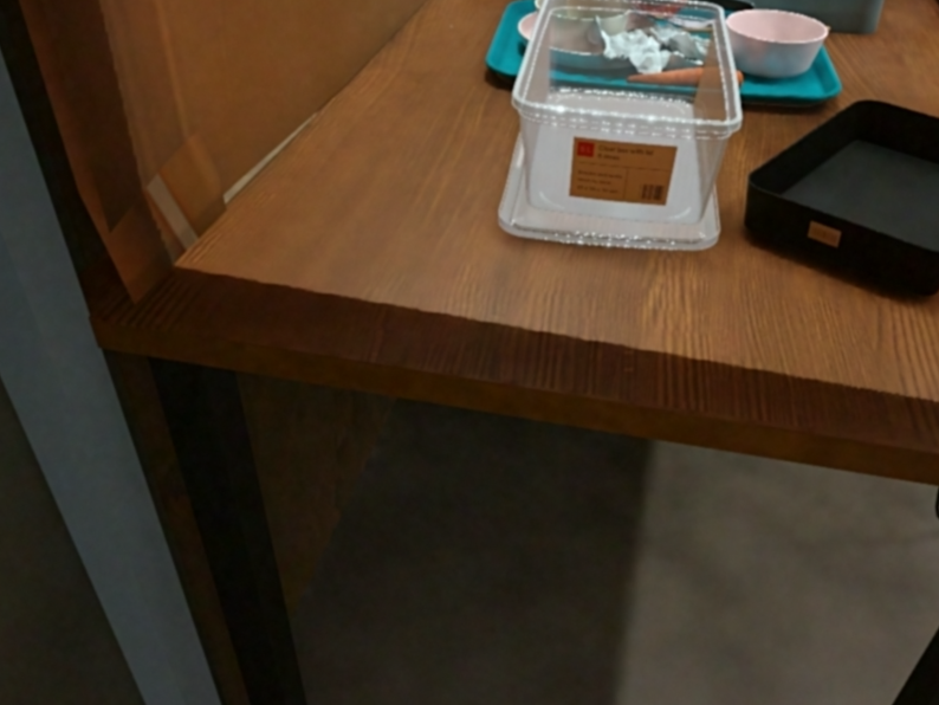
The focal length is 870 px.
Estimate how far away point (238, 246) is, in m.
0.721
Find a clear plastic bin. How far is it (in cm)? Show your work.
Position in the image: (617, 127)
Edges: (512, 97), (741, 118)
Size in pixels = √((741 − 512)² + (118 − 97)²) = 230 px
Actual size ≈ 18.4 cm
Distance from the camera = focal length × actual size ÷ size in pixels = 870 × 18.4 ÷ 230 = 69.6 cm
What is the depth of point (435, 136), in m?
0.898
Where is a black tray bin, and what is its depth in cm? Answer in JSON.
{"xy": [924, 189], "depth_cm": 83.0}
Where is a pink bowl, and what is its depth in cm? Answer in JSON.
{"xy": [781, 47], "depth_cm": 100.0}
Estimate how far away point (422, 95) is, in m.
0.982
